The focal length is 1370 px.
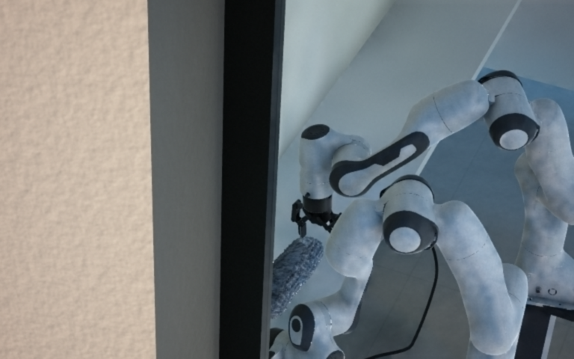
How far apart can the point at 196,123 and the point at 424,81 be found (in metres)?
2.323

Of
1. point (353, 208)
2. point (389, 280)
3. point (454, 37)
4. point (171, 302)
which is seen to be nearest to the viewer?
point (171, 302)

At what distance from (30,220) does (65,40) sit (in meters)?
0.410

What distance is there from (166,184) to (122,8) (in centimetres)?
36.0

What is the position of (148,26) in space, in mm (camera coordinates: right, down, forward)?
(-205, -226, 2035)

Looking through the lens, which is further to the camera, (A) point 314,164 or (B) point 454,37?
(B) point 454,37

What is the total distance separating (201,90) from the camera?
2.307 metres

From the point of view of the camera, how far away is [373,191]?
161.26 inches

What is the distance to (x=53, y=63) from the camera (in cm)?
215.6

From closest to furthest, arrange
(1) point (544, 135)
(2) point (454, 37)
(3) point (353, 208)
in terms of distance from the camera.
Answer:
(3) point (353, 208) < (1) point (544, 135) < (2) point (454, 37)

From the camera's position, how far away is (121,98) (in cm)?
213.9

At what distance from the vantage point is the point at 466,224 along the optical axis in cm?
301.2

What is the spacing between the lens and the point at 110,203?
2286mm

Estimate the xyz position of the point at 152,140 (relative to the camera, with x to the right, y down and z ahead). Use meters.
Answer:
(-0.212, -0.061, 2.174)

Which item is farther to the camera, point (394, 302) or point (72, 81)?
point (394, 302)

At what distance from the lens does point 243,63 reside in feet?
7.714

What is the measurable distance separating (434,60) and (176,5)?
2638 mm

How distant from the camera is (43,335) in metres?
2.566

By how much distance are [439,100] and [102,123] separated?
125.5 centimetres

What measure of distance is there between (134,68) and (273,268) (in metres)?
1.584

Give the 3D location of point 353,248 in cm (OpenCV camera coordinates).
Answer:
(14.8, 15.4, 306.8)

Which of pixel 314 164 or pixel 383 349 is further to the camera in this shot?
pixel 383 349

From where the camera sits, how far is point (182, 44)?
2176 mm
